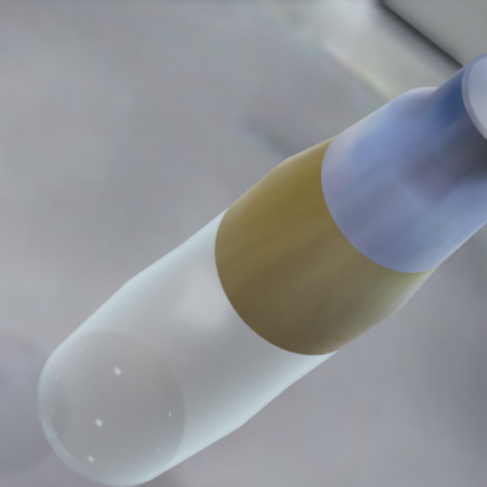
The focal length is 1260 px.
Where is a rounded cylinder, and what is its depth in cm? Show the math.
Position in the image: (259, 281)
Endpoints: (234, 202), (341, 349)
Apparent size = √((341 - 234)² + (349 - 202)²) = 182 px
Actual size ≈ 5.6 cm
Distance = focal length · actual size / apparent size = 1260 · 5.6 / 182 = 38.8 cm
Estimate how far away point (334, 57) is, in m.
0.677
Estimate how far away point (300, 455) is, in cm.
56.5
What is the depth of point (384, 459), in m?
0.584
